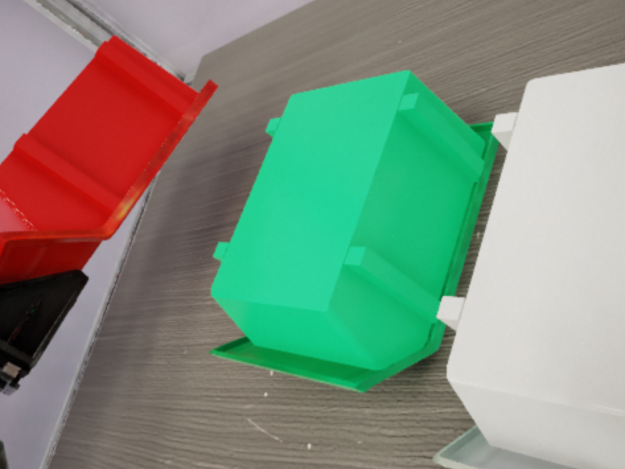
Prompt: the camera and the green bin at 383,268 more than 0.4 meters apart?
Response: nope

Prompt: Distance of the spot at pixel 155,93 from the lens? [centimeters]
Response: Around 45.7 centimeters.

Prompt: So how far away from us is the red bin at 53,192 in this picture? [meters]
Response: That's 0.414 meters.

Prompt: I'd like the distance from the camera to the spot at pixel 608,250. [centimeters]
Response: Somewhere near 23.7 centimeters.

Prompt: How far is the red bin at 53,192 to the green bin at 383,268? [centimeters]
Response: 21.7 centimeters or so.

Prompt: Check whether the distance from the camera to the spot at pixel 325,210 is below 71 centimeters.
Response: yep

